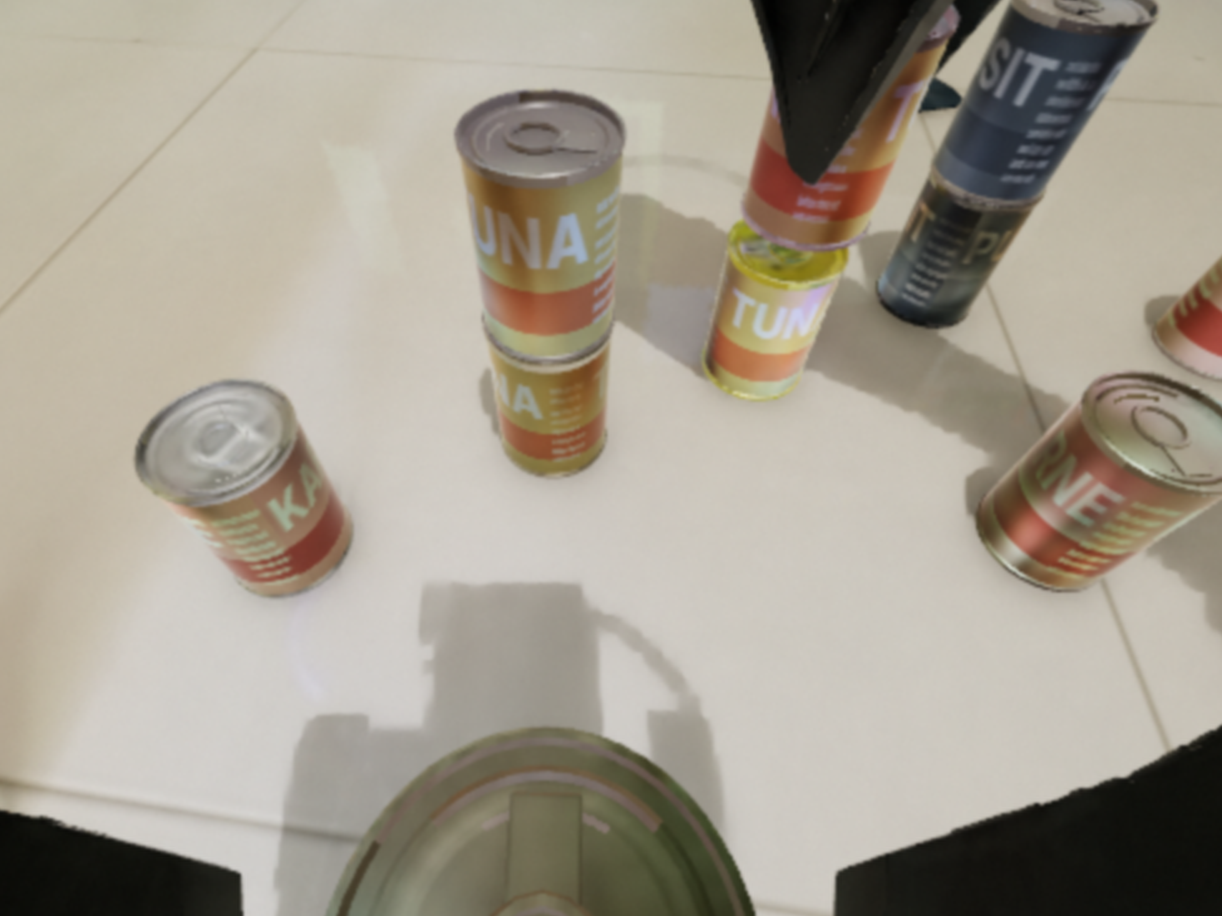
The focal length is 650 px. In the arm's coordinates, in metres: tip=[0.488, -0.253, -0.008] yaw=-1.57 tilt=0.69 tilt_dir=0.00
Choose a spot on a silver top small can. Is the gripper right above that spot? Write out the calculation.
Silver top small can: at (234, 465)
Where the gripper would land: (548, 879)
Gap right in the picture: about -0.110 m
Gap up in the picture: about 0.118 m
Picture right, in the arm's axes = (cos(yaw), sin(yaw)) = (cos(-1.57), sin(-1.57)) = (0.001, -1.000)
Picture up, in the arm's axes = (-sin(yaw), cos(yaw)) = (1.000, 0.001)
Move = gap right * picture right + gap up * picture up = -0.110 * (0.001, -1.000) + 0.118 * (1.000, 0.001) = (0.118, 0.110) m
Goal = tip + move = (0.488, -0.253) + (0.118, 0.110) = (0.606, -0.143) m
Length of the move = sqrt(0.118^2 + 0.110^2) = 0.161 m
Lined up (within 0.02 m)? 0.161 >= 0.02, so no
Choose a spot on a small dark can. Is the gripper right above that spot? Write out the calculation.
Small dark can: at (954, 242)
Where the gripper would land: (548, 879)
Gap right in the picture: about 0.202 m
Gap up in the picture: about 0.267 m
Picture right, in the arm's axes = (cos(yaw), sin(yaw)) = (cos(-1.57), sin(-1.57)) = (0.001, -1.000)
Picture up, in the arm's axes = (-sin(yaw), cos(yaw)) = (1.000, 0.001)
Move = gap right * picture right + gap up * picture up = 0.202 * (0.001, -1.000) + 0.267 * (1.000, 0.001) = (0.267, -0.202) m
Goal = tip + move = (0.488, -0.253) + (0.267, -0.202) = (0.755, -0.455) m
Length of the move = sqrt(0.267^2 + (-0.202)^2) = 0.335 m
Lined up (within 0.02 m)? 0.335 >= 0.02, so no
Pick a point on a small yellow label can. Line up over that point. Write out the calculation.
Small yellow label can: at (791, 297)
Where the gripper would land: (548, 879)
Gap right in the picture: about 0.103 m
Gap up in the picture: about 0.209 m
Picture right, in the arm's axes = (cos(yaw), sin(yaw)) = (cos(-1.57), sin(-1.57)) = (0.001, -1.000)
Picture up, in the arm's axes = (-sin(yaw), cos(yaw)) = (1.000, 0.001)
Move = gap right * picture right + gap up * picture up = 0.103 * (0.001, -1.000) + 0.209 * (1.000, 0.001) = (0.209, -0.103) m
Goal = tip + move = (0.488, -0.253) + (0.209, -0.103) = (0.697, -0.356) m
Length of the move = sqrt(0.209^2 + (-0.103)^2) = 0.233 m
Lined up already (within 0.02 m)? 0.233 >= 0.02, so no
